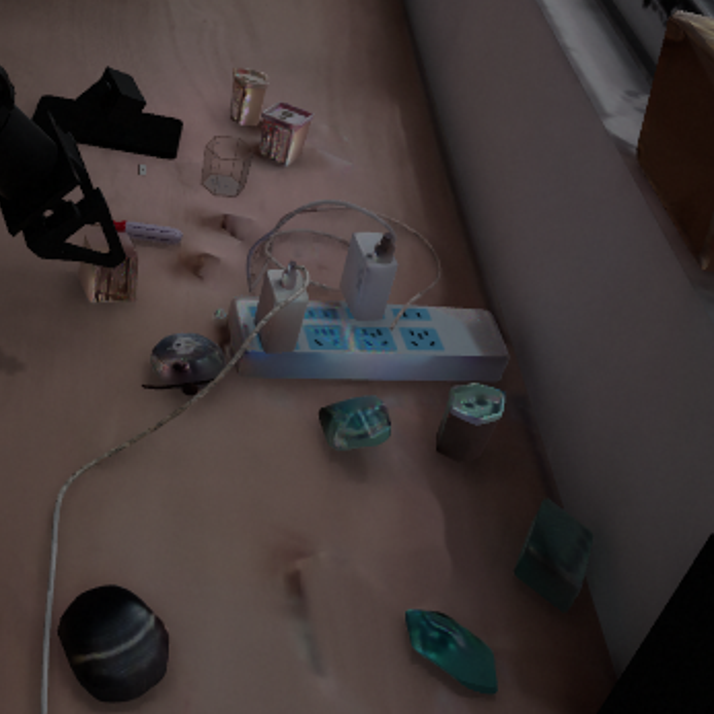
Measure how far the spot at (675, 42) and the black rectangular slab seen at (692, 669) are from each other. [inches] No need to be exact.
As the crow flies, the spot at (675, 42) to the black rectangular slab seen at (692, 669) is 17 inches.

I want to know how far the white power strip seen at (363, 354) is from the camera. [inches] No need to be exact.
Along the camera's viewing axis, the white power strip seen at (363, 354) is 38 inches out.

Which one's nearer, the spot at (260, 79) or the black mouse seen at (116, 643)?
Between the spot at (260, 79) and the black mouse seen at (116, 643), the one that comes first in depth is the black mouse seen at (116, 643).

